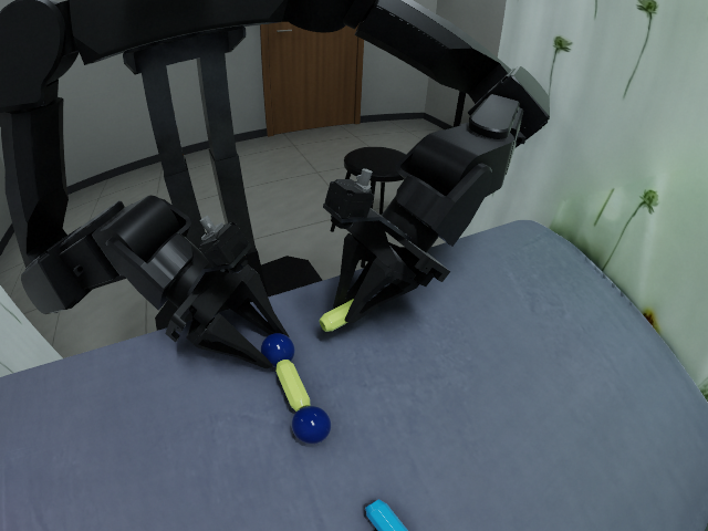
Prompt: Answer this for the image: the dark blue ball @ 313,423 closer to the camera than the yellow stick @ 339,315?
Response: yes

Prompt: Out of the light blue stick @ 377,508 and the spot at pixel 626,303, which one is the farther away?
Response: the spot at pixel 626,303

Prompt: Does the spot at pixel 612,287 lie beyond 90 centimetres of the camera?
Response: no

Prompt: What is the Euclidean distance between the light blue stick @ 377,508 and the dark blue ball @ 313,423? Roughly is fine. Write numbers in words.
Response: nine centimetres

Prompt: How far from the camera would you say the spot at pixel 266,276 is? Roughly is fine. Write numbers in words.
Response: one hundred nine centimetres

